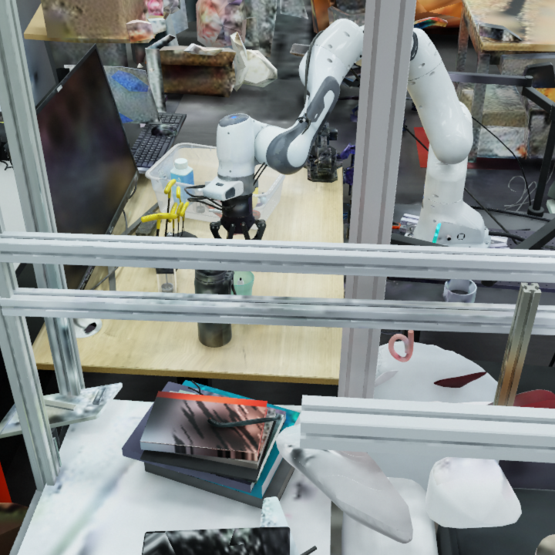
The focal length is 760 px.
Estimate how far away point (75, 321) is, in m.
1.916
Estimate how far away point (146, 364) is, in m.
1.782
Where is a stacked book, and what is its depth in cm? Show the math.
Pixel: (188, 427)
Opposite edges: (148, 419), (263, 431)
Size in pixels = sqrt((263 - 148)**2 + (431 - 419)**2) = 116 px
Real size ~ 22.8 cm
Depth = focal length * real size / size in pixels = 760 * 22.8 / 116 = 149.4 cm
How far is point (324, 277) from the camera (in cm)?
208.8
